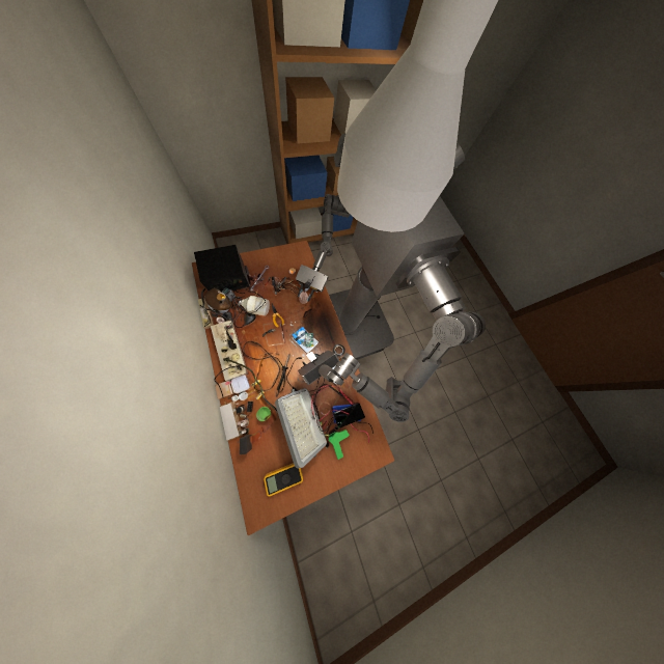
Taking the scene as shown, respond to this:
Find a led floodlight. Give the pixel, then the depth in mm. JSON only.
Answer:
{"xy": [303, 441], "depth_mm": 817}

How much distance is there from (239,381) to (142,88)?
1671 mm

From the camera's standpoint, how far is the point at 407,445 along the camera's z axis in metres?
1.69

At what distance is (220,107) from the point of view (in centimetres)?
125.9

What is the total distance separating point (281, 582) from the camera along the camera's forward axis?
1.01 m

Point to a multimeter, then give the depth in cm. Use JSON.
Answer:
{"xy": [277, 479], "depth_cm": 85.1}

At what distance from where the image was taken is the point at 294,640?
0.94 metres

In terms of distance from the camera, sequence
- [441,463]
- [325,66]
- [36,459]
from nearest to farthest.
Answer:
[36,459], [325,66], [441,463]

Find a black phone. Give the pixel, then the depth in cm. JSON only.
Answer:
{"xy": [344, 414], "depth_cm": 98.1}

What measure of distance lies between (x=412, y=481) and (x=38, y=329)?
2.09 metres

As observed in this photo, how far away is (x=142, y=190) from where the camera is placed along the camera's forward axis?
83.8cm

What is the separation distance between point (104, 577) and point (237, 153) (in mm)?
2115

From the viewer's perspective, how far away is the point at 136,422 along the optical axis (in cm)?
45.7

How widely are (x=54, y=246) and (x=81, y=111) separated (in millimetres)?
574

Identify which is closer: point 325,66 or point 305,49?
point 305,49

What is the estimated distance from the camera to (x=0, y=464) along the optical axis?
24.6 cm

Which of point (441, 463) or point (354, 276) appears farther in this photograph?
point (354, 276)

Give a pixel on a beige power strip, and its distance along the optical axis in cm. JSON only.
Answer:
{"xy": [220, 328], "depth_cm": 101.1}

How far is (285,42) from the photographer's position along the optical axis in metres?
0.96

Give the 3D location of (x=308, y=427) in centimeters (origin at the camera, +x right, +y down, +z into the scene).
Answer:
(-10.2, 41.8, 87.7)

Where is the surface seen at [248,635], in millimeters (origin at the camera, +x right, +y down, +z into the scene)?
(-257, 934, 620)
